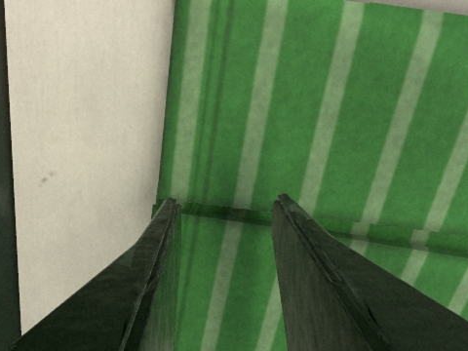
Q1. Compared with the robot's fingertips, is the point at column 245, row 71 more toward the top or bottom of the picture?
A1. The point at column 245, row 71 is closer to the top edge than the robot's fingertips.

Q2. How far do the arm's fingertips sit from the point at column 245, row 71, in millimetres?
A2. It measures 66 mm.

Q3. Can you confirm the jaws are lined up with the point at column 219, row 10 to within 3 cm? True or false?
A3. false

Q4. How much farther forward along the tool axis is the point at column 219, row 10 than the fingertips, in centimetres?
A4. Roughly 4.7 cm.

